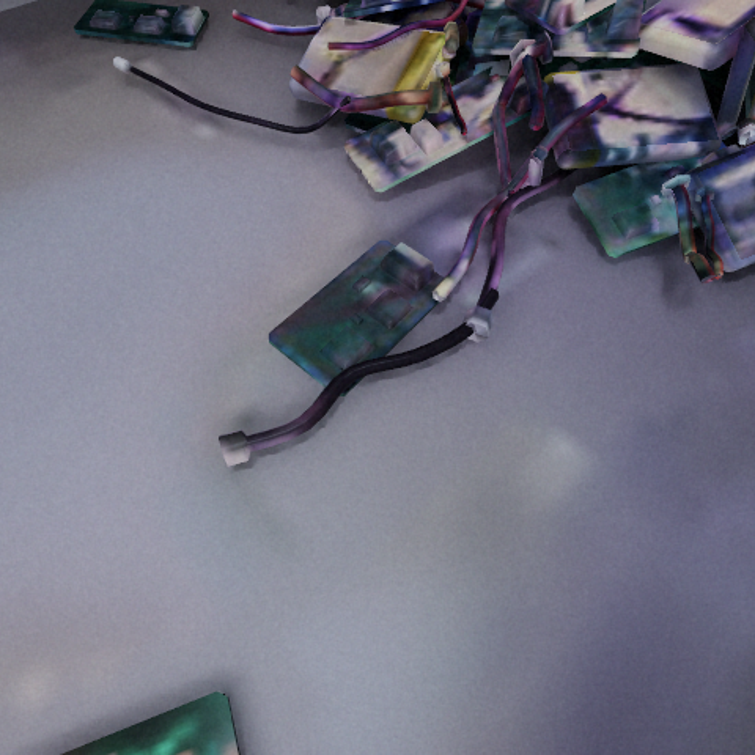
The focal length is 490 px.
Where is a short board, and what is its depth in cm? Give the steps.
Location: (145, 14)
Edges: (85, 14), (202, 27)
Size in pixels = sqrt((202 - 85)^2 + (27 - 14)^2) = 118 px
Actual size ≈ 3.2 cm
Distance from the camera = focal length * actual size / size in pixels = 490 * 3.2 / 118 = 13.3 cm
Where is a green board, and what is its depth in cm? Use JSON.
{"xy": [370, 313], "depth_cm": 8.7}
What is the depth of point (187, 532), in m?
0.070
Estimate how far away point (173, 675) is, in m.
0.061
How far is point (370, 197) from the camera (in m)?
0.106
